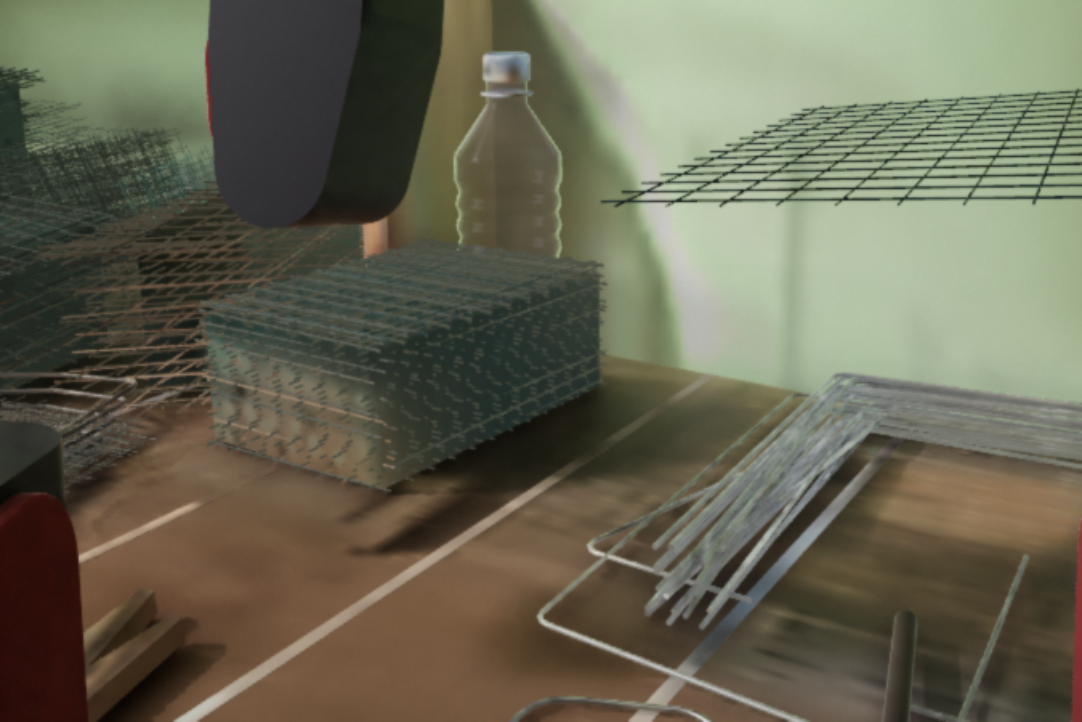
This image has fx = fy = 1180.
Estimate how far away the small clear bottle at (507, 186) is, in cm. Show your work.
True size ≈ 6.8 cm
Edges: (507, 98), (507, 253)
Size in the image = 253 − 98 = 155 px
Distance = focal length × true size / size in the image = 1180 × 6.8 / 155 = 51.8 cm
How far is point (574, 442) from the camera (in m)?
0.45
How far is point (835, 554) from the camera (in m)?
0.36
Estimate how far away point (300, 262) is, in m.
0.52
